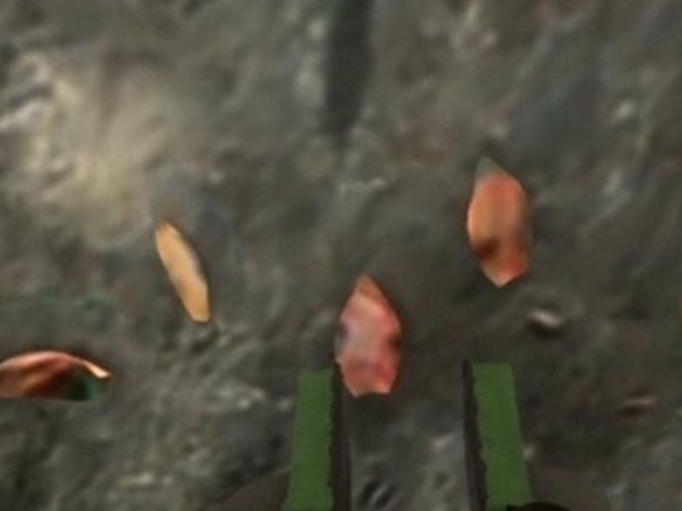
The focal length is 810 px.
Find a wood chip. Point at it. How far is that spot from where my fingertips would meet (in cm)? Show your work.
Where the fingertips would meet: at (407, 408), depth ≈ 15.7 cm
Wood chip: at (369, 370), depth ≈ 17.1 cm
Forward = object depth − fingertip depth = 17.1 − 15.7 = 1.4 cm
Right of the fingertips ≈ -0.8 cm
Down from the fingertips ≈ -0.4 cm
Distance = √(forward² + right² + down²) = √(1.4² + (-0.8)² + (-0.4)²) = 1.7 cm
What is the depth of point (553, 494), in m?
0.123
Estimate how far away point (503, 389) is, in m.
0.144
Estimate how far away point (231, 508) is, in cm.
12.4
